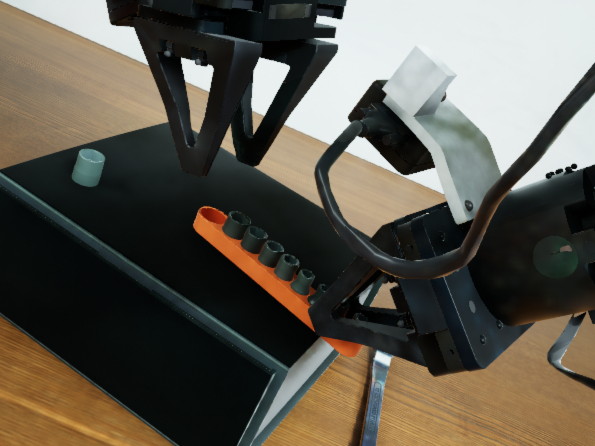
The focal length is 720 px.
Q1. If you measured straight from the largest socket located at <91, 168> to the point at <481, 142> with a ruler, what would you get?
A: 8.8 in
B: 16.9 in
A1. A: 8.8 in

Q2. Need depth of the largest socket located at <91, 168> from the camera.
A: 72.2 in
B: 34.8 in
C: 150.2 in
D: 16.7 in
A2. D: 16.7 in

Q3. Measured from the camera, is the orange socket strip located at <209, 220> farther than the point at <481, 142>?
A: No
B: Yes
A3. B: Yes

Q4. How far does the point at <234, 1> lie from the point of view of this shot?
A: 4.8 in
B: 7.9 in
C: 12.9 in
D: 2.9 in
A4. C: 12.9 in

